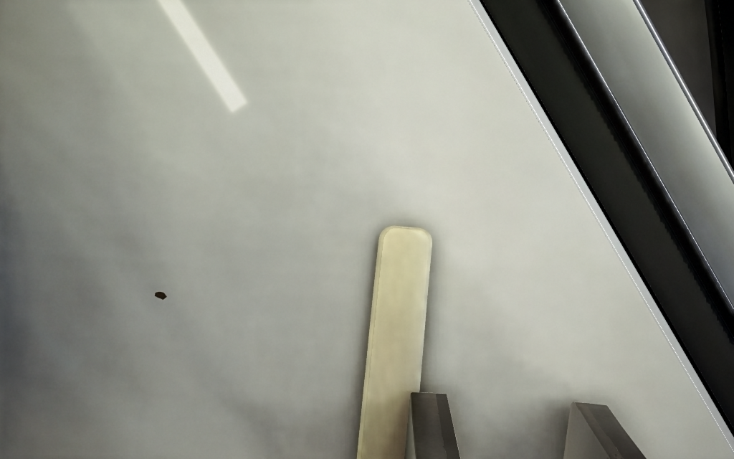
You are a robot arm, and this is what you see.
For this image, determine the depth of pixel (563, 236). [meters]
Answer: Roughly 0.163 m.
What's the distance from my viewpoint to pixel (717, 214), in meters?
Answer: Roughly 0.215 m.
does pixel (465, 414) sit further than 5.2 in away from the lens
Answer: Yes.
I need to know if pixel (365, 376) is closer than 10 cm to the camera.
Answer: No.
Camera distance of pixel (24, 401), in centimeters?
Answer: Roughly 16.9 cm.
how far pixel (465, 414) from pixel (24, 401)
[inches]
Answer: Roughly 3.6 in.
